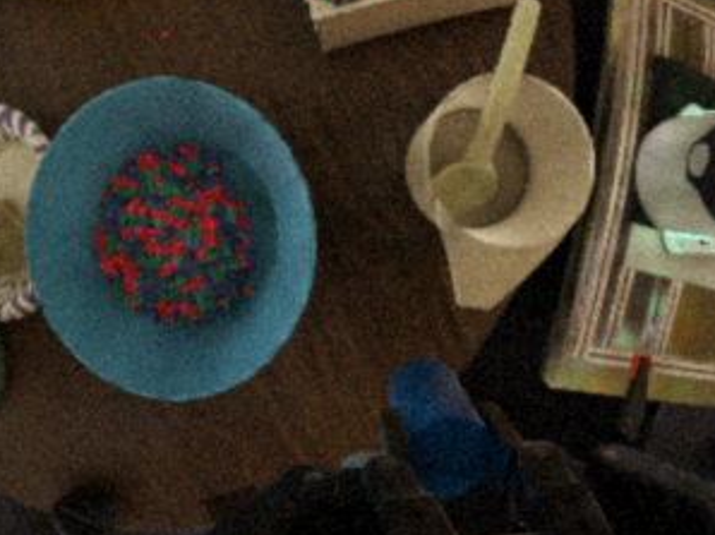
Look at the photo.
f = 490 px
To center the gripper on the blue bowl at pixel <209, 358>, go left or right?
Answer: Left
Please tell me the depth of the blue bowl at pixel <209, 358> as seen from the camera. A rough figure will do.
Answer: Around 0.28 meters
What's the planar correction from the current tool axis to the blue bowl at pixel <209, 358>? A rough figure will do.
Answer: 0.11 meters left, 0.01 meters down
